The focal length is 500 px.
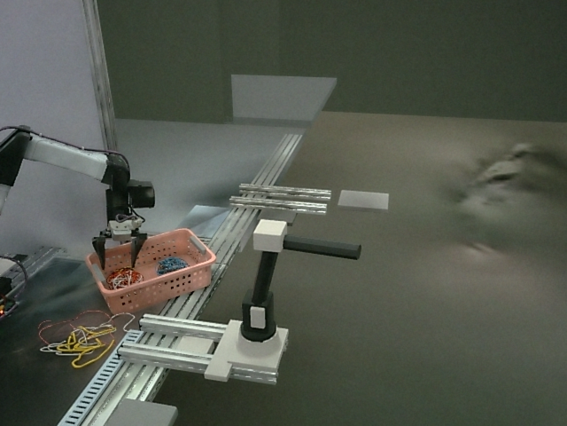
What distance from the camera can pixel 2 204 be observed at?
1166 millimetres

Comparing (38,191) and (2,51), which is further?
(38,191)

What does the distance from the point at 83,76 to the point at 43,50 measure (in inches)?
4.63

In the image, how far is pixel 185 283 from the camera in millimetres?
1290

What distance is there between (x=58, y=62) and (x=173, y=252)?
592 mm

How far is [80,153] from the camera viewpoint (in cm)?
119.2

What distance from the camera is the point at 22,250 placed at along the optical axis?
1.574 meters

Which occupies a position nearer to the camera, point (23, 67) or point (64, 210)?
point (23, 67)

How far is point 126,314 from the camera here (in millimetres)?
1228

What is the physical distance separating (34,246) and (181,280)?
0.593 meters

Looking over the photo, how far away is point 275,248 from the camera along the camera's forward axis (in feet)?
2.856

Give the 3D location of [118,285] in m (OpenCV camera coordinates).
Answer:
(-0.413, 0.181, 1.241)

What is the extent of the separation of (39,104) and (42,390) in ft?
2.452

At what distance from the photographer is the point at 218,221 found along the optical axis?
1.675 m

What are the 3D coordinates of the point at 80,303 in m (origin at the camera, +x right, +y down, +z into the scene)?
(-0.520, 0.232, 1.269)

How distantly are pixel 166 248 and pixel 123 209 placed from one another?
217mm

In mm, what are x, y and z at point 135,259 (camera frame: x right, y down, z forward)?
(-394, 124, 1319)

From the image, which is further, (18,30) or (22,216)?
(22,216)

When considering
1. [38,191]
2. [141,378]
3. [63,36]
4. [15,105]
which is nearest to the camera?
[141,378]

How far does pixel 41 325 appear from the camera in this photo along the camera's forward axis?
1194 millimetres

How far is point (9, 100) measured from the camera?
4.418 feet

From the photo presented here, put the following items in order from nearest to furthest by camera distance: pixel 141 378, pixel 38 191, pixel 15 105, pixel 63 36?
1. pixel 141 378
2. pixel 63 36
3. pixel 15 105
4. pixel 38 191

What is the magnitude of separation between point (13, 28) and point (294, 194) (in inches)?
39.94
